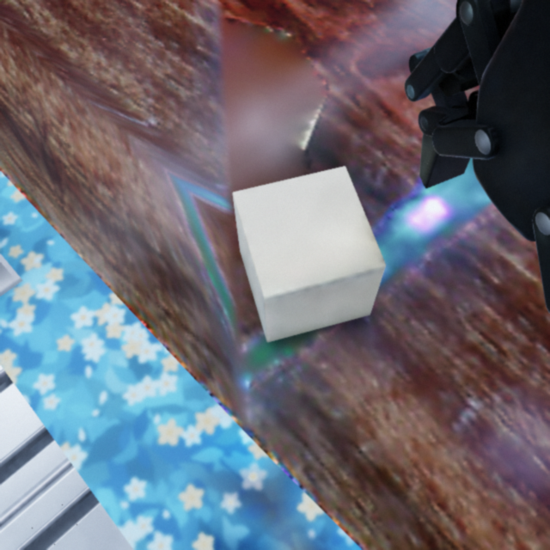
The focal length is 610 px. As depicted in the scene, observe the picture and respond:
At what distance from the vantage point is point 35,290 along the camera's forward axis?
345 millimetres

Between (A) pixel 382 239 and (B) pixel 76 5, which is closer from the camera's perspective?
(A) pixel 382 239

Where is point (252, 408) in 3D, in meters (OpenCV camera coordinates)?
(-0.012, 0.069, 0.312)

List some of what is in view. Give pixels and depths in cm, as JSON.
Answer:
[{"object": "cream block", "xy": [282, 240], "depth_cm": 29.0}]

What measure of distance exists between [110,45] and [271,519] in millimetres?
338

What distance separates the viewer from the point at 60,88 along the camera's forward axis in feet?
1.367

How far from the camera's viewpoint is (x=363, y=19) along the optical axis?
1.461 feet

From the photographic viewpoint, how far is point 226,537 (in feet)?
0.933

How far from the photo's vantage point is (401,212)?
0.367m

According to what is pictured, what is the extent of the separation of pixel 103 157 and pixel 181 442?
191 mm

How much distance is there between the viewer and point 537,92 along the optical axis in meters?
0.155

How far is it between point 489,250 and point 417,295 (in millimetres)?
54

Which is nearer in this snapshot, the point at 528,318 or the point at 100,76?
the point at 528,318

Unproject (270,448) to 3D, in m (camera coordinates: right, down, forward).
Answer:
(-0.002, 0.086, 0.303)

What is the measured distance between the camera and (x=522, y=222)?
0.613ft

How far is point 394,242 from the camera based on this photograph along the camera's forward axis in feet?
1.171

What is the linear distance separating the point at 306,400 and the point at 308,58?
0.808 feet

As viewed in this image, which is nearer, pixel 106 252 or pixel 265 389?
pixel 265 389
